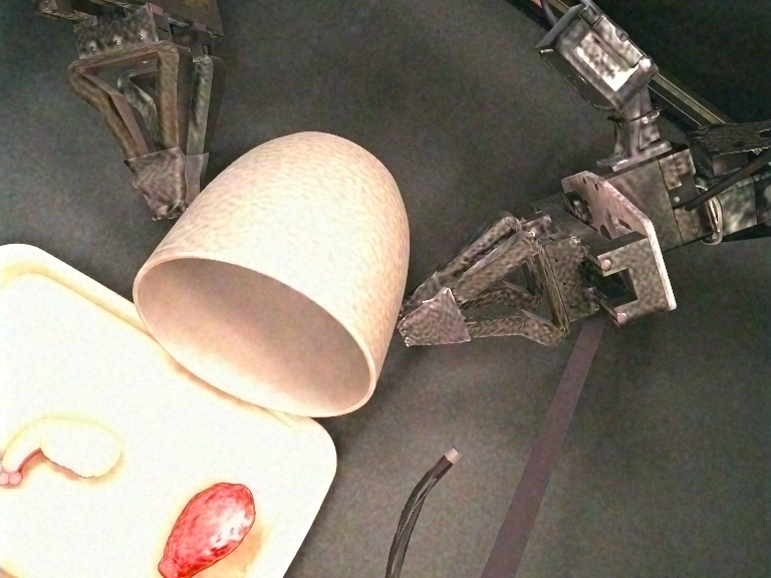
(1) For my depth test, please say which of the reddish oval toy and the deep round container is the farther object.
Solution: the deep round container
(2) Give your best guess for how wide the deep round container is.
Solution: 111 mm
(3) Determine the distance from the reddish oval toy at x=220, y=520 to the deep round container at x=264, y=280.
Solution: 135 mm
